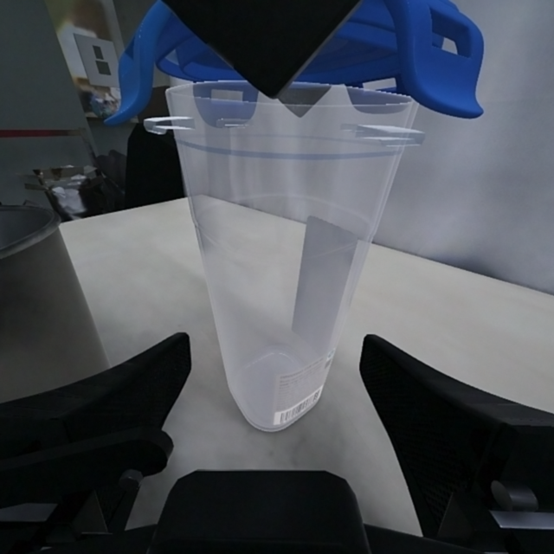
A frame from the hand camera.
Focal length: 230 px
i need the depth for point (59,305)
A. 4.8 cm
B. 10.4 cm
B.
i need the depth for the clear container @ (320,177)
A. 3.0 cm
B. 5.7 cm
B.
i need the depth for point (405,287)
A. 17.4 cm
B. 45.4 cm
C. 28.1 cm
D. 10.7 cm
C.
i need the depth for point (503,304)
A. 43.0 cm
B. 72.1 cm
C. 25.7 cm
C.
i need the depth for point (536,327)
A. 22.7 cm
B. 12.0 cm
A.
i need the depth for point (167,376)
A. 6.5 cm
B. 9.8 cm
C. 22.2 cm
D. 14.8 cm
B.
